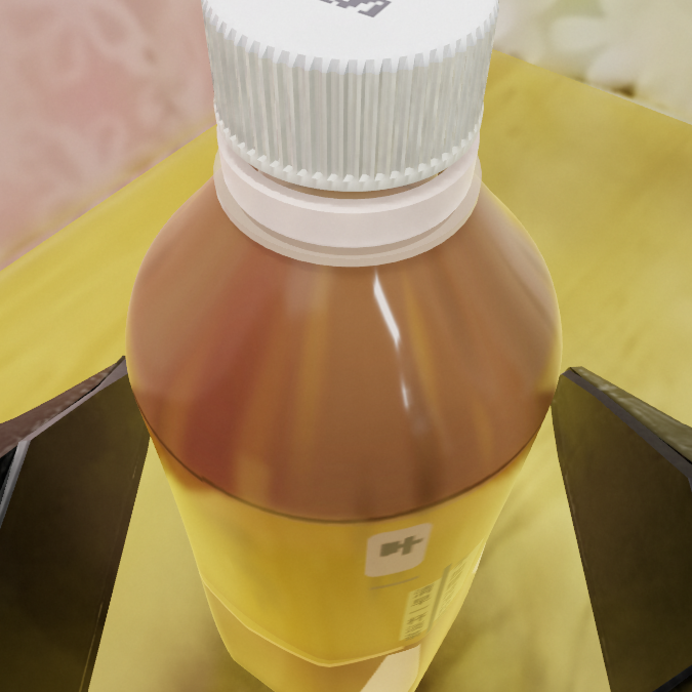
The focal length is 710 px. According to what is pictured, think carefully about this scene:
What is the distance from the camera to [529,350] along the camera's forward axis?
9.0cm

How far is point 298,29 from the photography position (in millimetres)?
61

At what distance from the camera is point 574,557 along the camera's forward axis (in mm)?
223

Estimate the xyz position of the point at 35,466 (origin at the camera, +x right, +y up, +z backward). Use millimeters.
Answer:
(-43, -17, -98)

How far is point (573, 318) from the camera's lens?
283 mm

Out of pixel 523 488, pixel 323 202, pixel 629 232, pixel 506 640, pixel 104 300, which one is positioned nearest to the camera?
pixel 323 202

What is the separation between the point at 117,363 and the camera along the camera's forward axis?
0.14 m

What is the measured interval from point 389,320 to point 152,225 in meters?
0.26

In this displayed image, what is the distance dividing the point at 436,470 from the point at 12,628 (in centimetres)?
6.0

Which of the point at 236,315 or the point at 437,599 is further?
the point at 437,599

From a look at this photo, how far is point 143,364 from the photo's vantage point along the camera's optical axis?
0.09m

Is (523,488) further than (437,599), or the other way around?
(523,488)

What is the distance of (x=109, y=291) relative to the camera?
289 mm

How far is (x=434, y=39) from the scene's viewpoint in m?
0.06

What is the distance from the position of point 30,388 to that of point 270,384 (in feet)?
0.68

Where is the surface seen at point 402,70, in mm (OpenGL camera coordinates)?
(5, 24, -60)

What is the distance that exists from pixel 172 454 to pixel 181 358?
0.01 metres
